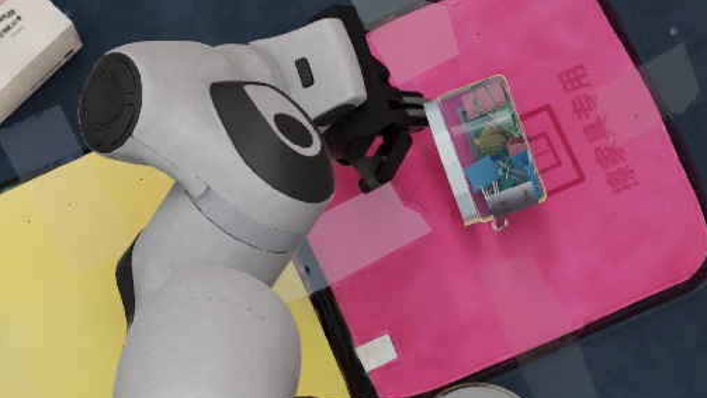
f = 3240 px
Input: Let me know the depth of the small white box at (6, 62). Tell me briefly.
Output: 2.49 m from the camera.
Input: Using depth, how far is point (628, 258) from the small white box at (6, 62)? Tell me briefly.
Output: About 0.50 m apart.
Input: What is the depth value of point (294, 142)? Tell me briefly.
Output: I'd estimate 2.17 m.
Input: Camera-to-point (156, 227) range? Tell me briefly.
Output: Approximately 2.20 m.
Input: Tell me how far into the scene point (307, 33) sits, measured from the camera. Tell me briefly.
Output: Around 2.27 m.
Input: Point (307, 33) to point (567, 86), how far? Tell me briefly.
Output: About 0.32 m apart.
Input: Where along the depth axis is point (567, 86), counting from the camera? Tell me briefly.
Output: Point (567, 86) sits about 2.52 m away.
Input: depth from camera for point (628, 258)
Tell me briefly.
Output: Approximately 2.48 m.
